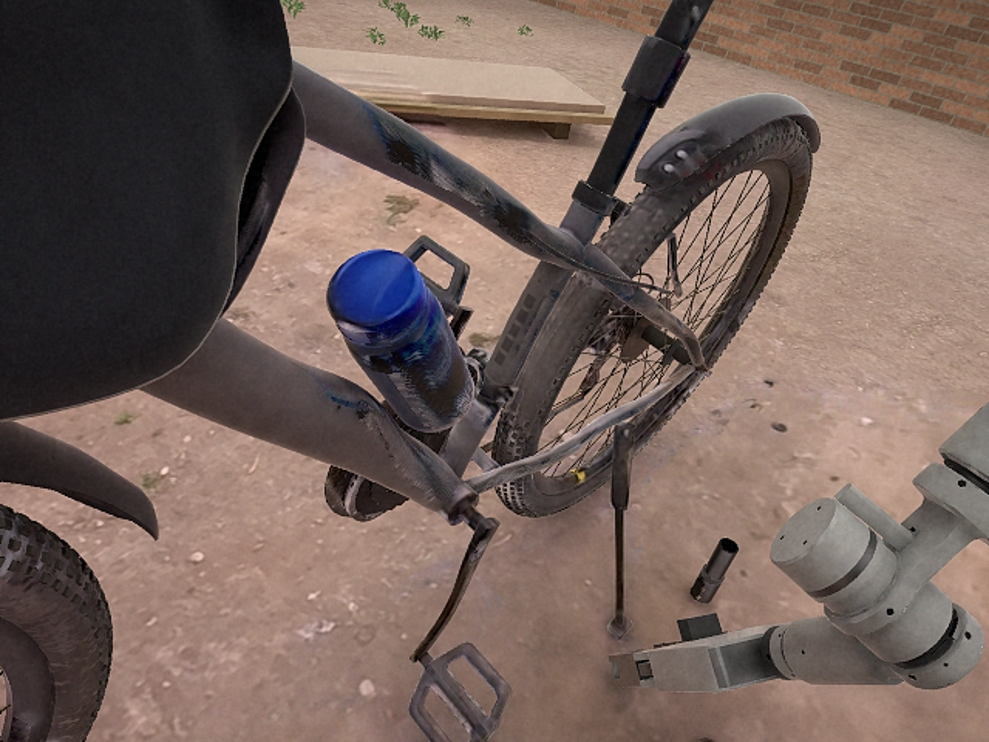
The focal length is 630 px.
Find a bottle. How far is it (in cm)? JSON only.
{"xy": [433, 387], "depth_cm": 45.5}
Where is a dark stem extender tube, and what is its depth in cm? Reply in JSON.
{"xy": [713, 574], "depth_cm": 92.2}
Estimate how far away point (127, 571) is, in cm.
84.3
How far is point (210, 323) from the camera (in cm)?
23.6
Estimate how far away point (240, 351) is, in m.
0.33
